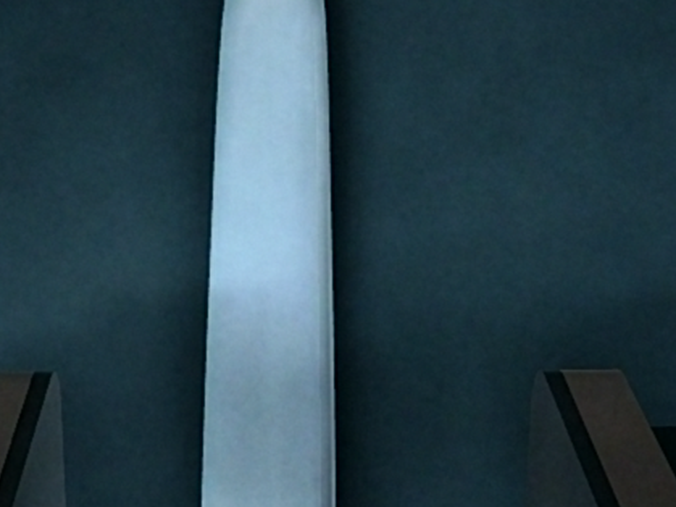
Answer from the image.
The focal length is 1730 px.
A string stretched from the light blue toothbrush @ (267, 460) to point (94, 276) would measure 1 inch.
Point (596, 194) lies at roughly 7 inches from the camera.
The distance from the camera to point (460, 436) is 7 inches.
